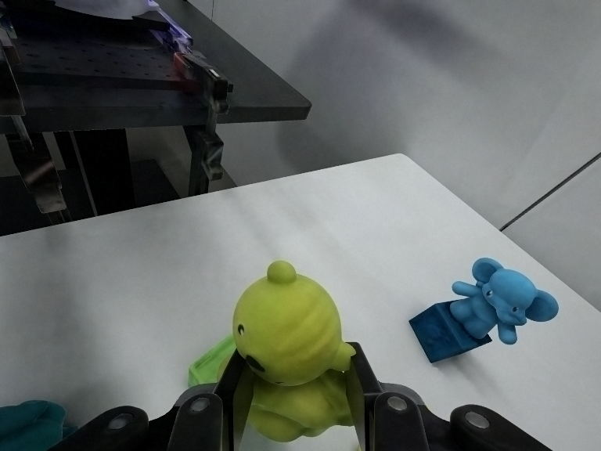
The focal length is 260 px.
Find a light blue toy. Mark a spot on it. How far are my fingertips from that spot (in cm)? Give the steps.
Where the fingertips would meet: pixel (299, 359), depth ≈ 11.9 cm
Light blue toy: pixel (508, 300), depth ≈ 25.4 cm
Forward = object depth − fingertip depth = 25.4 − 11.9 = 13.5 cm
Right of the fingertips ≈ 20.2 cm
Down from the fingertips ≈ 1.2 cm
Straight-line distance = √(forward² + right² + down²) = √(13.5² + 20.2² + 1.2²) = 24.3 cm
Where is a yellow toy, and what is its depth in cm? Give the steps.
Location: (283, 406)
Edge pixels: (243, 358), (342, 341)
Span in pixels = √((342 − 243)² + (358 − 341)²) = 100 px
True span ≈ 3.9 cm
Distance from the camera = focal length × true span / span in pixels = 260 × 3.9 / 100 = 10.1 cm
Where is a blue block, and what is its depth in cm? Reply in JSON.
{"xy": [444, 341], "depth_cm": 30.6}
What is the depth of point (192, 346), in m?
0.25
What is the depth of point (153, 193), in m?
1.04
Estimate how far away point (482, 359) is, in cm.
35.0
